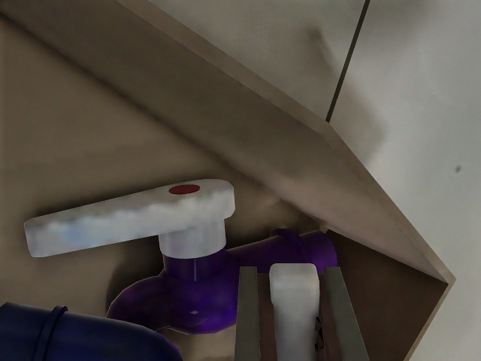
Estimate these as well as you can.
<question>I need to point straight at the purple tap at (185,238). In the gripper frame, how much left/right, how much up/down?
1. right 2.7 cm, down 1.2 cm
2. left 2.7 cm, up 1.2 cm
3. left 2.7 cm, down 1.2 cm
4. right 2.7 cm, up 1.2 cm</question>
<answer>3</answer>
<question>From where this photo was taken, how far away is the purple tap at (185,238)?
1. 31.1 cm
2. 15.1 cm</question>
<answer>2</answer>
